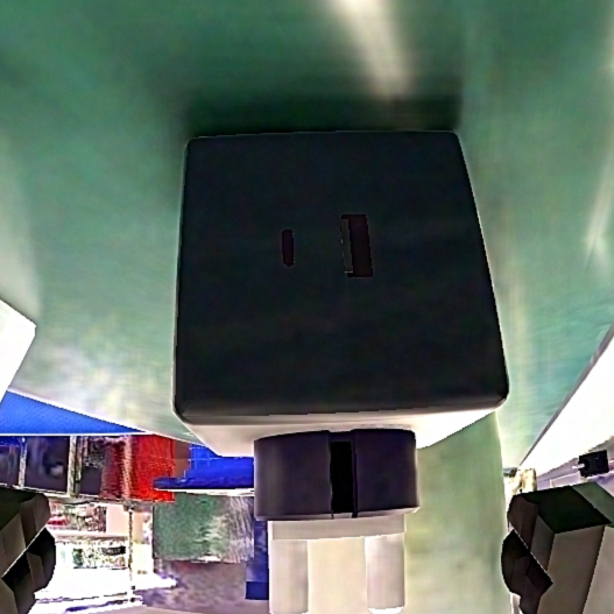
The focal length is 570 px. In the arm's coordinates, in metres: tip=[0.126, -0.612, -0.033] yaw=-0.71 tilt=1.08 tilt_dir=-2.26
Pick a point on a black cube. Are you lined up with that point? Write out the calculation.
Black cube: at (326, 247)
Where the gripper would land if lowered straight down: (276, 429)
Error right in the image: about 0.010 m
Error up in the image: about 0.008 m
Image right, in the arm's axes = (cos(yaw), sin(yaw)) = (cos(-0.71), sin(-0.71)) = (0.758, -0.652)
Image up, in the arm's axes = (-sin(yaw), cos(yaw)) = (0.652, 0.758)
Move = error right * image right + error up * image up = 0.010 * (0.758, -0.652) + 0.008 * (0.652, 0.758) = (0.013, 0.000) m
New position = tip + move = (0.126, -0.612) + (0.013, 0.000) = (0.139, -0.612) m
Length of the move = sqrt(0.013^2 + 0.000^2) = 0.013 m
Lined up (within 0.02 m)? 0.013 < 0.02, so yes
